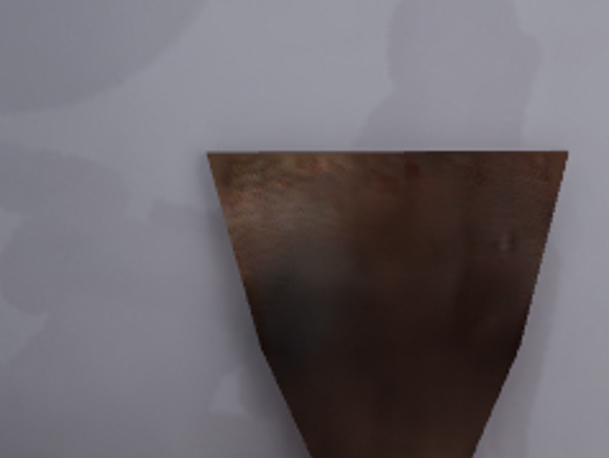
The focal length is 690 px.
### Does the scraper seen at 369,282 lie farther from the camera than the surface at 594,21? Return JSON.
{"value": true}

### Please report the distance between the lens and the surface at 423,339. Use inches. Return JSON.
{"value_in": 6.2}

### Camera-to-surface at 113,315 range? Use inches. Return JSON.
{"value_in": 6.7}

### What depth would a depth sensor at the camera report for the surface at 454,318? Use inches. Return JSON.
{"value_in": 6.1}

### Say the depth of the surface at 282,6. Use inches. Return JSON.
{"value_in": 5.4}

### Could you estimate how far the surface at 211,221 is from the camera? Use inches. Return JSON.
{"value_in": 6.2}

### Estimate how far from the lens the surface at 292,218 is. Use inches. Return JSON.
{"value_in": 6.0}

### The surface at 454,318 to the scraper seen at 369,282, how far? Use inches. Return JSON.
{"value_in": 0.8}

